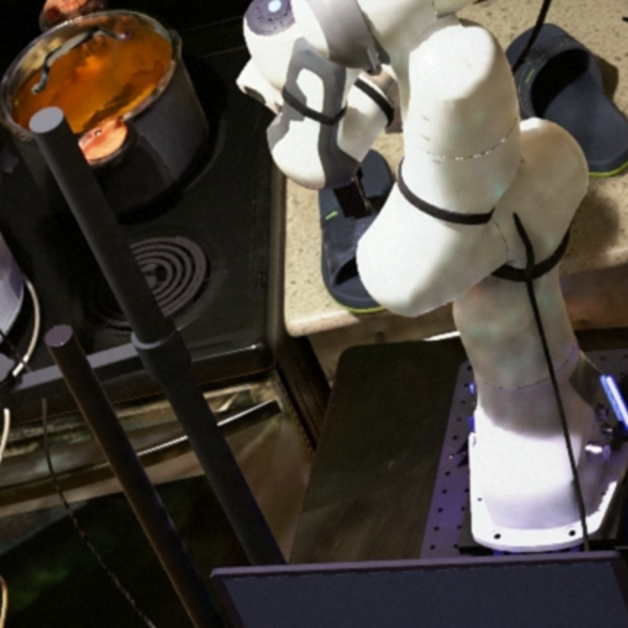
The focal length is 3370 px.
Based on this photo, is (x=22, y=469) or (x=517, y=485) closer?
(x=517, y=485)

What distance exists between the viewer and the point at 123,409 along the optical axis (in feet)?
12.586

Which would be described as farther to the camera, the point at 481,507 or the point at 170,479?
the point at 170,479

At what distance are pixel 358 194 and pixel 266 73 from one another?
20.7 centimetres

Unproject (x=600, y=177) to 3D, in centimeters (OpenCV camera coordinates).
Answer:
(32.9, -15.6, 385.6)

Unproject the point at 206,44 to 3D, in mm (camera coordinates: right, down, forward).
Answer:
(-133, -334, 4173)

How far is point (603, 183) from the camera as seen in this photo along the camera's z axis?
384.8 centimetres

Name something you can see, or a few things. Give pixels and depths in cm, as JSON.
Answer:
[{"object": "dark pot", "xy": [175, 127], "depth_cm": 394.8}]

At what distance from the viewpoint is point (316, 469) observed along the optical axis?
3.681 metres

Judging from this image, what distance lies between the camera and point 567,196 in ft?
10.846

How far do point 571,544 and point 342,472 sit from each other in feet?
1.098

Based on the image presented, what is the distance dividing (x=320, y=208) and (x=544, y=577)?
3.374ft

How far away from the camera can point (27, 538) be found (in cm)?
398.2

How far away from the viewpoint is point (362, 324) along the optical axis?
12.763 ft

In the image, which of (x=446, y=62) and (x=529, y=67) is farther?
(x=529, y=67)

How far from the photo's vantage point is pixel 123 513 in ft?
12.956

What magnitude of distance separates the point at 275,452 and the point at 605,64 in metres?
0.610

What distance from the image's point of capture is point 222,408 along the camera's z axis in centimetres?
381.7
